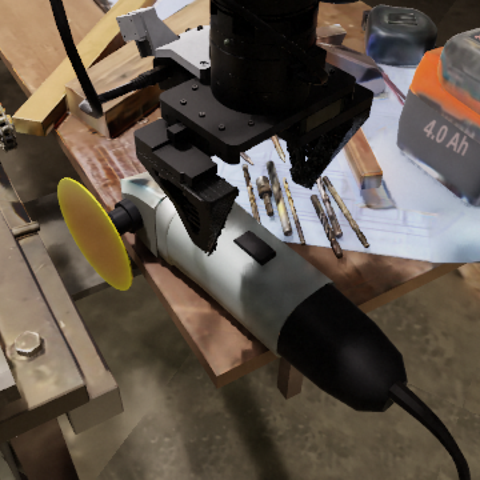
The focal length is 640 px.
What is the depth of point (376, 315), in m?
1.617
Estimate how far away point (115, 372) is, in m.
1.468
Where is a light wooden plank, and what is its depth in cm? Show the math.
Position in the image: (47, 114)
Edges: (37, 89), (63, 113)
Apparent size = sqrt((63 - 37)^2 + (113 - 89)^2) = 35 px
True size: about 3.8 cm
Distance from the camera = focal length * true size / apparent size = 640 * 3.8 / 35 = 69.5 cm
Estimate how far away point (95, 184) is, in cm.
60.2
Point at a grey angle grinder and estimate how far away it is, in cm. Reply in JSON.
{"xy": [326, 324], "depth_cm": 42.2}
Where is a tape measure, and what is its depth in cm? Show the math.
Position in the image: (380, 24)
Edges: (365, 32), (435, 41)
Apparent size = sqrt((435 - 365)^2 + (41 - 32)^2) = 71 px
True size: about 8.1 cm
Distance from the camera = focal length * true size / apparent size = 640 * 8.1 / 71 = 73.0 cm
